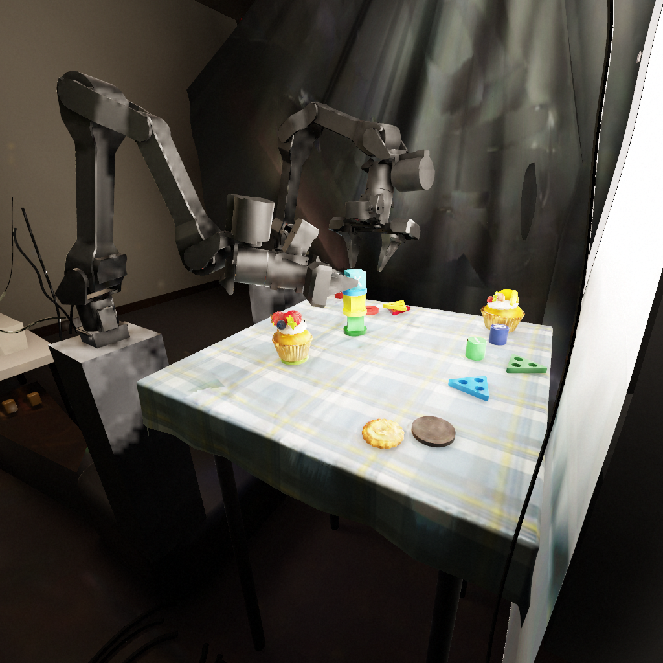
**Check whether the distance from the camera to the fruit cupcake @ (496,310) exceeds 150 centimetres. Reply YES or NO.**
NO

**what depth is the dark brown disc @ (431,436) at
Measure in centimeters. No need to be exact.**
35 centimetres

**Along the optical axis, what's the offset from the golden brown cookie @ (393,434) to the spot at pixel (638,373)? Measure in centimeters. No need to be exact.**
19 centimetres

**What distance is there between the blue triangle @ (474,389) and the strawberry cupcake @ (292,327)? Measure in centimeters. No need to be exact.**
26 centimetres

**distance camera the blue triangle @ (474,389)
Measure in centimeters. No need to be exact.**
42 centimetres

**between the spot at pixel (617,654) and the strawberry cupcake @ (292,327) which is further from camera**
the strawberry cupcake @ (292,327)

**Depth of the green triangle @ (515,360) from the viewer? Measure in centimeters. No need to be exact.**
49 centimetres

